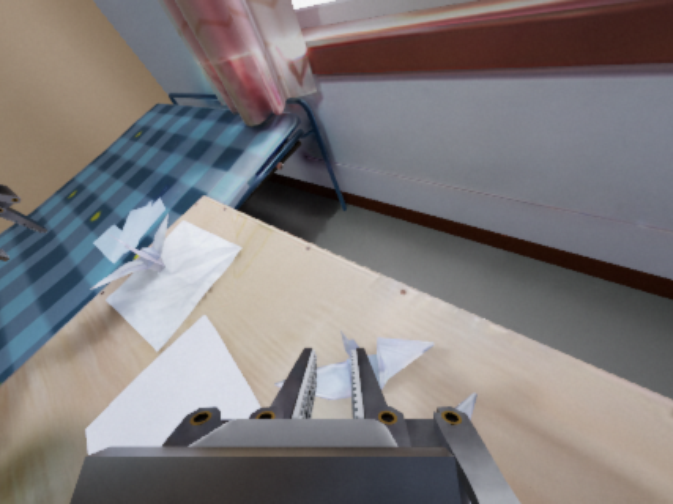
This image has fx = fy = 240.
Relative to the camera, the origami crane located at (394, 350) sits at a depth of 0.230 metres.
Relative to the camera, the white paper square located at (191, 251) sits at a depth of 0.499 metres.
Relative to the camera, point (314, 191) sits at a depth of 1.528 metres.
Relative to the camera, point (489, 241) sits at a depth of 1.008 metres.
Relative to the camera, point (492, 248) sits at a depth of 1.018 metres.
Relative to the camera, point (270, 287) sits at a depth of 0.393 metres.
